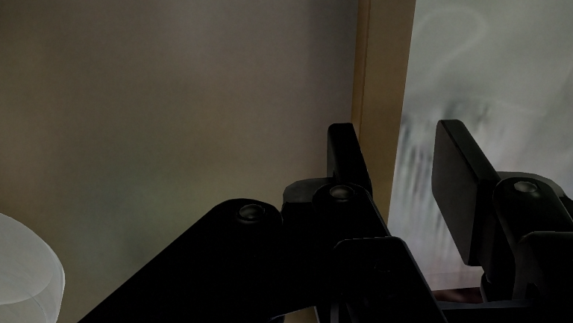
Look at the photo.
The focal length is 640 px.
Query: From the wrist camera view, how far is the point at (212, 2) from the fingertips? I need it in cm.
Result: I'd put it at 6.1 cm.
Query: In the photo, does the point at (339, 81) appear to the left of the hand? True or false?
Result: true
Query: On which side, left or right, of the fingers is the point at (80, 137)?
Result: For the point at (80, 137), it's left.
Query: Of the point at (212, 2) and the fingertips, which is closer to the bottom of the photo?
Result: The fingertips are closer to the bottom edge than the point at (212, 2).
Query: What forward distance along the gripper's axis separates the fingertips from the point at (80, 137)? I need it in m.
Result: 0.019 m in the pointing direction.
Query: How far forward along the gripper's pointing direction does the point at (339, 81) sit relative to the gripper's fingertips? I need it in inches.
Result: Something like 0.6 in.
